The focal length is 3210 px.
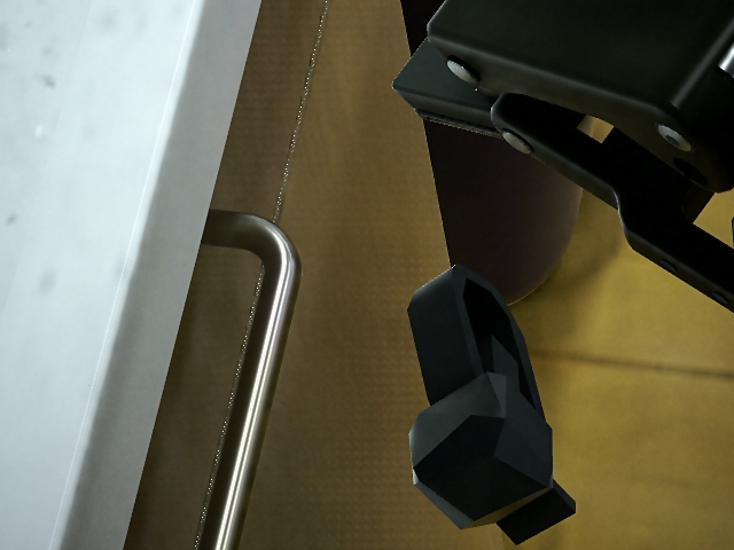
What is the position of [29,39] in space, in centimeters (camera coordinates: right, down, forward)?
(-6.0, -4.2, 57.5)

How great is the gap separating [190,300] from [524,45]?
284 millimetres

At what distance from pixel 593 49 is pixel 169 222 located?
159 millimetres

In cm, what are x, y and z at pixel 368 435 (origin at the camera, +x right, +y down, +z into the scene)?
(0.1, 4.7, 92.8)

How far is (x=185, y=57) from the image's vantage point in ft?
1.87

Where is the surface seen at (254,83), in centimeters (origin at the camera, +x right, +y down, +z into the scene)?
(-2.6, -4.5, 74.5)

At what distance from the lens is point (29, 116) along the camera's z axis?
0.57m

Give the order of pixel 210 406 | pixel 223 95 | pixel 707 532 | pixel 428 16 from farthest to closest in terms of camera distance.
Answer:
pixel 707 532, pixel 428 16, pixel 210 406, pixel 223 95

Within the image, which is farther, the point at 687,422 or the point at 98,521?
the point at 687,422

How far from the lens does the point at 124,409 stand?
55.4 cm

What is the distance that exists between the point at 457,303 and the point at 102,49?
15.33 inches

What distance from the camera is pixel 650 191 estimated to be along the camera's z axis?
457mm

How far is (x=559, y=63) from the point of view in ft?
1.40

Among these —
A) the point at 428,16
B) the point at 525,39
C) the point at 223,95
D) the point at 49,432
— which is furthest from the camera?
the point at 428,16

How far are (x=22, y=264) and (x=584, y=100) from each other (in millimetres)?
151

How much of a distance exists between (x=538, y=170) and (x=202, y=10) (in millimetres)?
839

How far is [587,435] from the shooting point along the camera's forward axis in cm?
148.6

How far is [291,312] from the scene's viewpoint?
0.68 m

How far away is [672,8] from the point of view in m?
0.42

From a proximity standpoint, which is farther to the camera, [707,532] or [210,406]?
[707,532]

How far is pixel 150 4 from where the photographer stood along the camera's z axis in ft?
1.89

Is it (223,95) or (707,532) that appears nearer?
(223,95)
